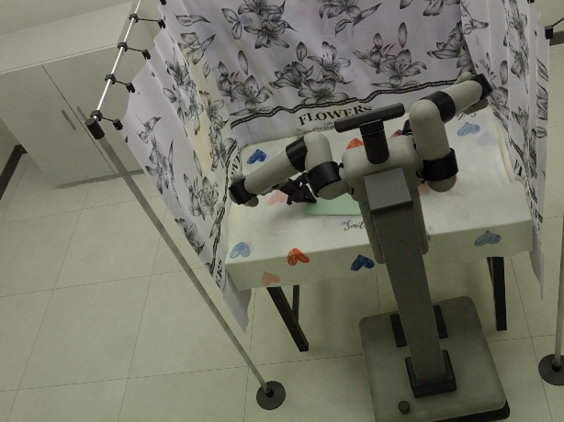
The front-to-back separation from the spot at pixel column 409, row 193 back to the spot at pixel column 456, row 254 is 0.6 meters.
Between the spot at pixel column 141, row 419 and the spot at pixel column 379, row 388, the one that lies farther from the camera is the spot at pixel column 141, row 419.
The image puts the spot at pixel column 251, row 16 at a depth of 2.1 meters.
